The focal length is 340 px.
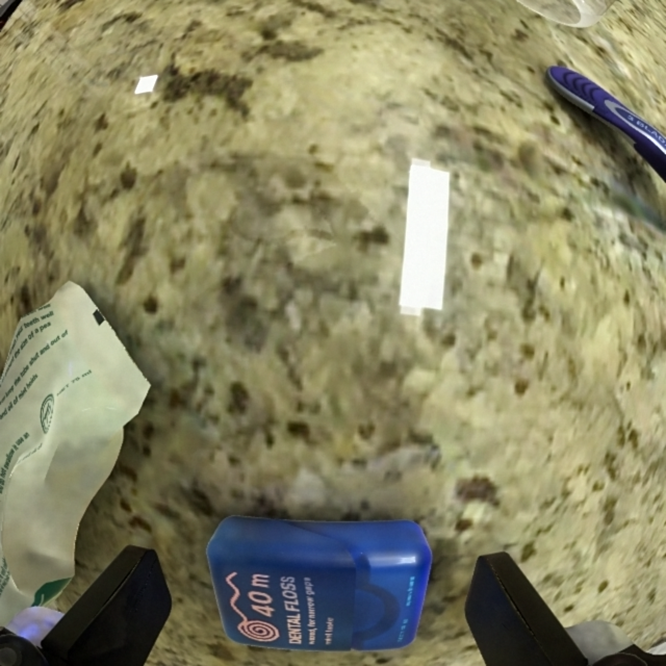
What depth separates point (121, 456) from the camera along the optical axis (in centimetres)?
7.8

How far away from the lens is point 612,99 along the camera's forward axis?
0.213 feet

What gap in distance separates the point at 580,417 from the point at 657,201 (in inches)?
3.30

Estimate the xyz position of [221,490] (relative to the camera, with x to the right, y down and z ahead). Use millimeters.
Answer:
(-29, 40, 78)

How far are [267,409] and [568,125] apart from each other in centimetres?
12.2

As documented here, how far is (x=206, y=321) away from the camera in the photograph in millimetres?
77

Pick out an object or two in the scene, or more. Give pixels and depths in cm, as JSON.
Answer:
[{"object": "purple razor", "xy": [564, 77], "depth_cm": 6.9}]

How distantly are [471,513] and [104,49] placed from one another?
0.197 metres

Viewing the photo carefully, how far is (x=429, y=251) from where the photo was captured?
76 mm

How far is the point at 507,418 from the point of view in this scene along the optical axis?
7.7 centimetres

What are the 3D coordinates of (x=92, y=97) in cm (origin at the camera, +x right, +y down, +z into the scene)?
(-8.2, -8.0, 7.5)

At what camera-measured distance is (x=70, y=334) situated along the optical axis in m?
0.066

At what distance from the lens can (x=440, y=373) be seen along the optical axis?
77 millimetres

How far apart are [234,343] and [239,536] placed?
0.045 m

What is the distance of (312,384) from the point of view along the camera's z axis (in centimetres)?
7.7
